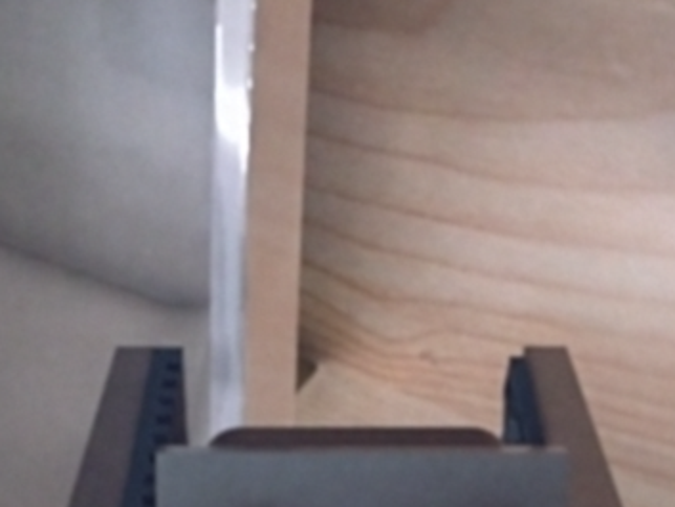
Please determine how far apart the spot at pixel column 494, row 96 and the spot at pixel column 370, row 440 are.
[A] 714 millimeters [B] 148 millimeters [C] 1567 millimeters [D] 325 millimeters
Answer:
[B]
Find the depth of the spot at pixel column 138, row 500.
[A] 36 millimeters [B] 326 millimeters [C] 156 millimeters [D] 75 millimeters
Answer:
[C]
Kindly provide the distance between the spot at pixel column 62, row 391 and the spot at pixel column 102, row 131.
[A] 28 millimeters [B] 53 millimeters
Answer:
[B]
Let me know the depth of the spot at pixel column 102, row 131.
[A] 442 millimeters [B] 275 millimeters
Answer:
[B]
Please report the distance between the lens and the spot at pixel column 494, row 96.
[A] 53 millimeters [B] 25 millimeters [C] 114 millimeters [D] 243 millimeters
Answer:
[D]
